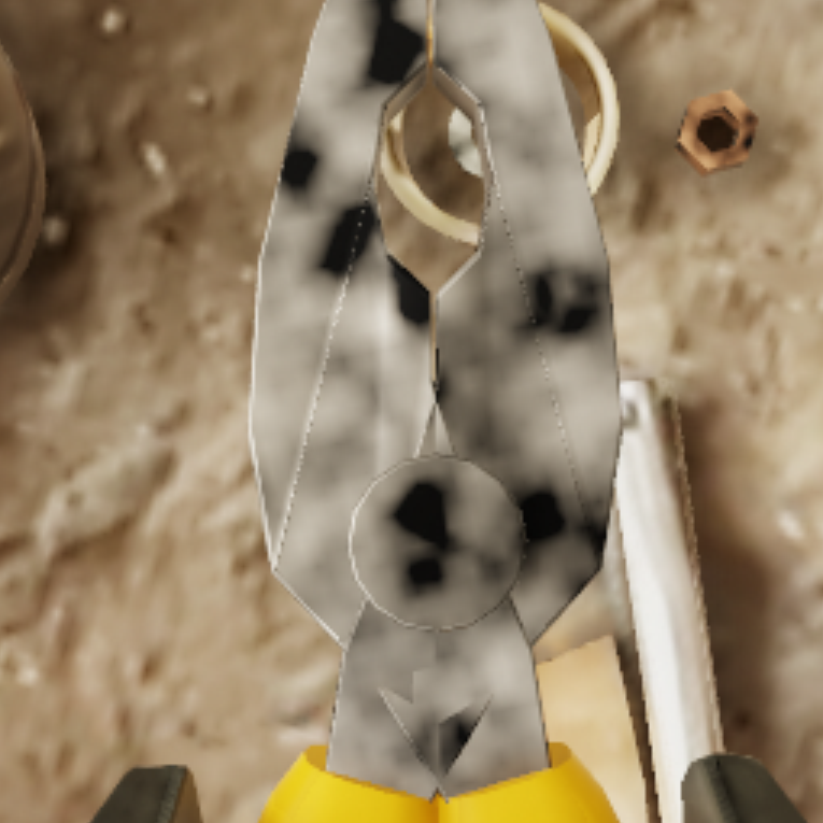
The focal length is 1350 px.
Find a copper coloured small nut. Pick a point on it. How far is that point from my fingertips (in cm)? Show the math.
Where the fingertips would meet: at (440, 806), depth ≈ 10.7 cm
Copper coloured small nut: at (743, 140), depth ≈ 24.9 cm
Ahead = object depth − fingertip depth = 24.9 − 10.7 = 14.2 cm
Right of the fingertips ≈ 5.9 cm
Down from the fingertips ≈ -9.5 cm
Straight-line distance = √(ahead² + right² + down²) = √(14.2² + 5.9² + (-9.5)²) = 18.1 cm
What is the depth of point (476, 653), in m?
0.098
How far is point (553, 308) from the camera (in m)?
0.097
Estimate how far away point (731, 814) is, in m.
0.094
